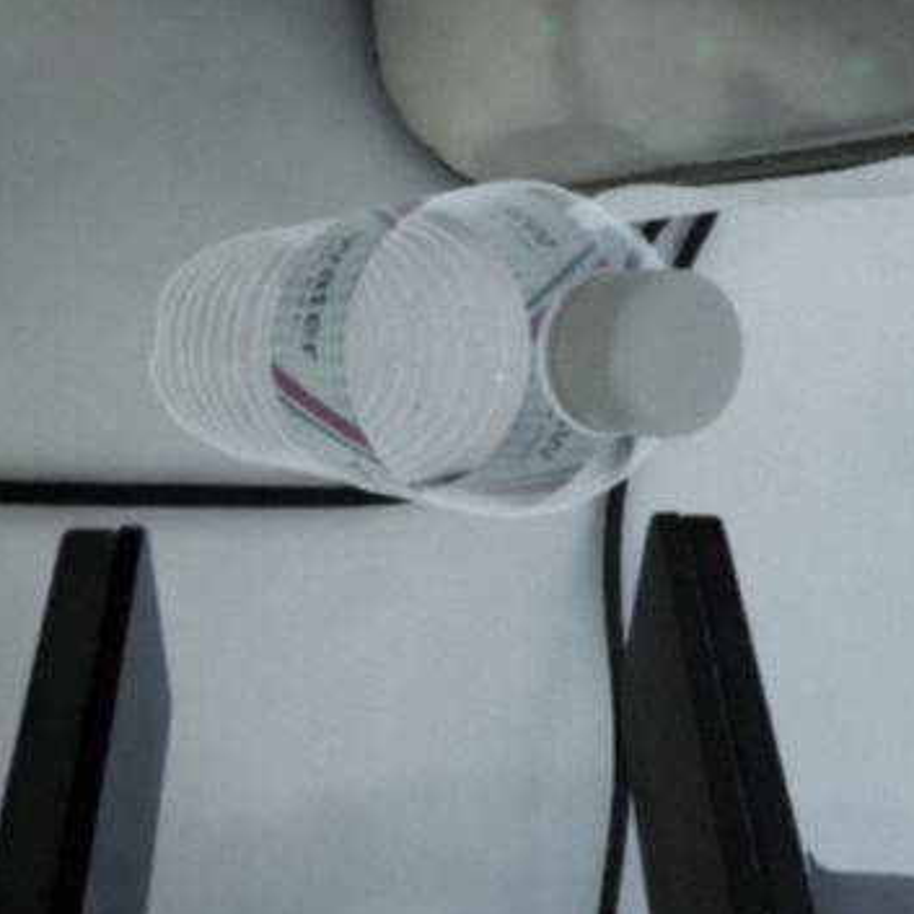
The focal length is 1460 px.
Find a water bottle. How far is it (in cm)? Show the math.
Position in the image: (387, 361)
Edge pixels: (399, 496), (412, 199)
Size in pixels = sqrt((412 - 399)^2 + (496 - 199)^2) = 297 px
True size ≈ 5.7 cm
Distance from the camera = focal length * true size / size in pixels = 1460 * 5.7 / 297 = 28.0 cm
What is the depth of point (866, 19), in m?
0.256
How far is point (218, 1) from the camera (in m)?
0.393
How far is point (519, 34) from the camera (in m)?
0.341
